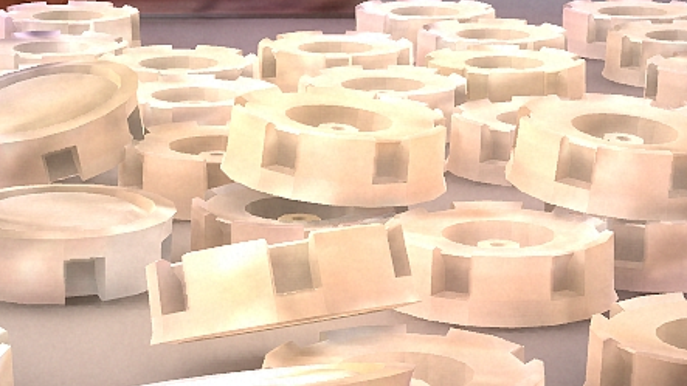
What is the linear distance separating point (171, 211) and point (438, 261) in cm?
8.1

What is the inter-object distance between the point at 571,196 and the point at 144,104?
0.20 metres

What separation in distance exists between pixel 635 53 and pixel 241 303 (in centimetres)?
45.0

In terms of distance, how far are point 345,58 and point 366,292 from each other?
1.230 feet

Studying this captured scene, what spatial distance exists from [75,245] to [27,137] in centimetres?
9.9

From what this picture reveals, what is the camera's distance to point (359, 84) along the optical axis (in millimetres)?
833

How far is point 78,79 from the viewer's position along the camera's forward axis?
72.4cm

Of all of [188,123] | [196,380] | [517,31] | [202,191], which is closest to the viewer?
[196,380]

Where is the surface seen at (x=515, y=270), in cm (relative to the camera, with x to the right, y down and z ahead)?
(4.4, 2.0, 57.8)

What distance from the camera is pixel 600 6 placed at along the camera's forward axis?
1.01 meters

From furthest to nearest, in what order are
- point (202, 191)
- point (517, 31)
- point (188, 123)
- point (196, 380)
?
point (517, 31) > point (188, 123) > point (202, 191) > point (196, 380)

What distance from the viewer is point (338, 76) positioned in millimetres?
833

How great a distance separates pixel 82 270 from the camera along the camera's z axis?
60.3cm

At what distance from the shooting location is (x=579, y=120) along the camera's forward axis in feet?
2.13

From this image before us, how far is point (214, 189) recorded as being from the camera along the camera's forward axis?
0.65m

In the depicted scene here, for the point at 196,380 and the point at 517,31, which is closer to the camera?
the point at 196,380

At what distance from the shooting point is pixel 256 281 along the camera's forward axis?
0.50 meters

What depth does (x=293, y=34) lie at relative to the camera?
0.92 meters

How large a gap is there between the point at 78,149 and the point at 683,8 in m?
0.39

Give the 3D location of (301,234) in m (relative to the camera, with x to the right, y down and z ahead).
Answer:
(-0.011, 0.011, 0.605)

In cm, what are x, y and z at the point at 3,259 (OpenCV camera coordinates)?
(-9.0, 1.8, 59.6)
